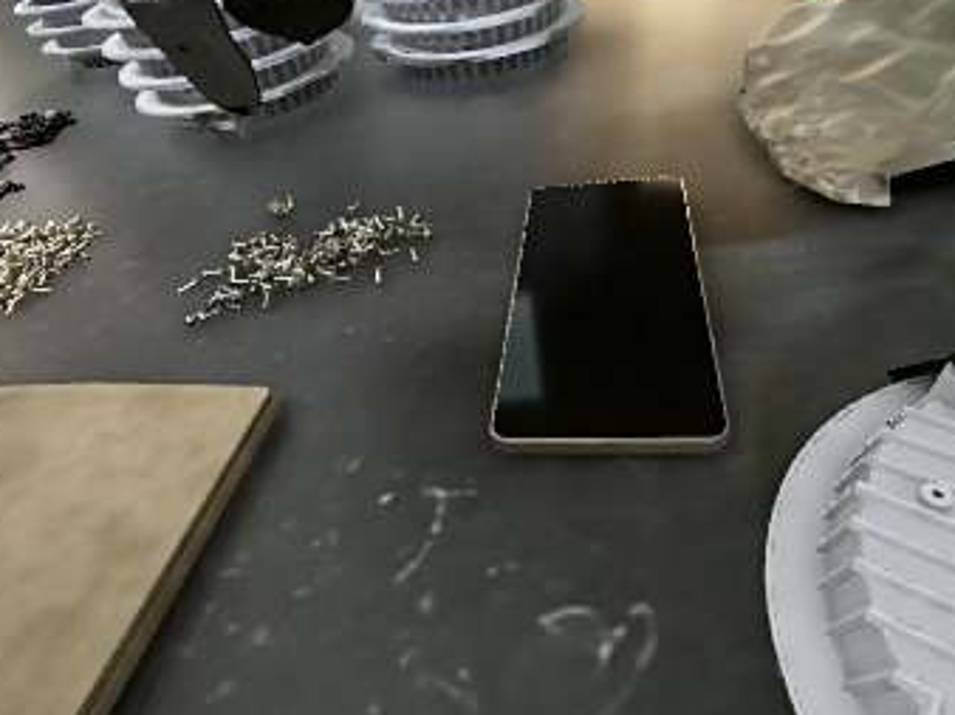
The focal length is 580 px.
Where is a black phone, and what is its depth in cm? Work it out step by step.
Pixel: (597, 340)
Endpoints: (509, 315), (708, 315)
Apparent size = 708 - 509 = 199 px
Real size ≈ 7.9 cm
Depth = focal length * real size / apparent size = 580 * 7.9 / 199 = 23.0 cm
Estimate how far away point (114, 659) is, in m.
0.158
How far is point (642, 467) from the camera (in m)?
0.190
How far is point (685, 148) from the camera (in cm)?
33.6
